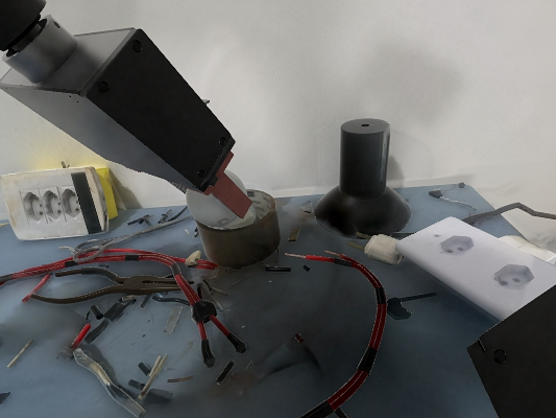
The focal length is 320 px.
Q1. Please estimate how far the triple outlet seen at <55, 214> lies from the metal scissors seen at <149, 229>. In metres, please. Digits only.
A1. 0.125

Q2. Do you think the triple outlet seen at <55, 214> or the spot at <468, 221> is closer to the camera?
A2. spot at <468, 221>

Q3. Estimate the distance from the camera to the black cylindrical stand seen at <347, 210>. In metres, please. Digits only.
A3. 0.348

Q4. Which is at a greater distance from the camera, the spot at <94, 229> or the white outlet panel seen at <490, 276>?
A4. spot at <94, 229>

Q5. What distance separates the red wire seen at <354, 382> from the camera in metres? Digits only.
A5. 0.204

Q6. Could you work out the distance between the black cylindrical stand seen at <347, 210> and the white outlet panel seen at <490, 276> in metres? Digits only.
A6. 0.150

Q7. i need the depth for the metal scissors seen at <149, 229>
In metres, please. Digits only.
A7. 0.397

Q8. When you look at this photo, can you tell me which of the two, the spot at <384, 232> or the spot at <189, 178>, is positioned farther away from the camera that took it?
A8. spot at <384, 232>

